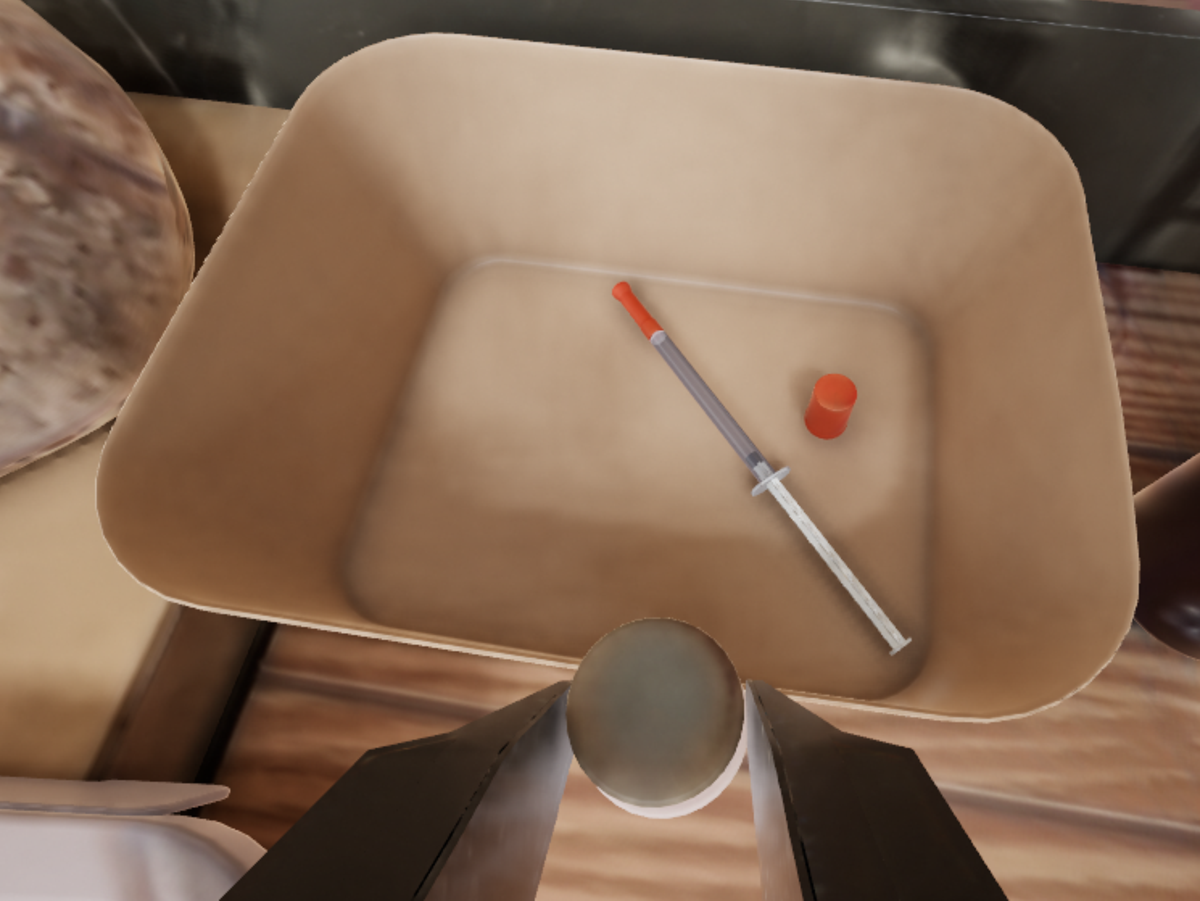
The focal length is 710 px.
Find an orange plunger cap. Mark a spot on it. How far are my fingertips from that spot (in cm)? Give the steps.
Where the fingertips would meet: at (662, 701), depth ≈ 9.4 cm
Orange plunger cap: at (836, 398), depth ≈ 26.4 cm
Forward = object depth - fingertip depth = 26.4 - 9.4 = 17.0 cm
Right of the fingertips ≈ 5.6 cm
Down from the fingertips ≈ -4.9 cm
Total distance = √(forward² + right² + down²) = √(17.0² + 5.6² + (-4.9)²) = 18.6 cm
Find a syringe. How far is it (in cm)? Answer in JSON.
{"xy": [706, 402], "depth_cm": 28.0}
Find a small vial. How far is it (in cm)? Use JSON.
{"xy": [624, 700], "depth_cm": 7.8}
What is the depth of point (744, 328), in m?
0.31
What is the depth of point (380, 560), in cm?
26.3
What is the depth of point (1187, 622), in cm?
22.9
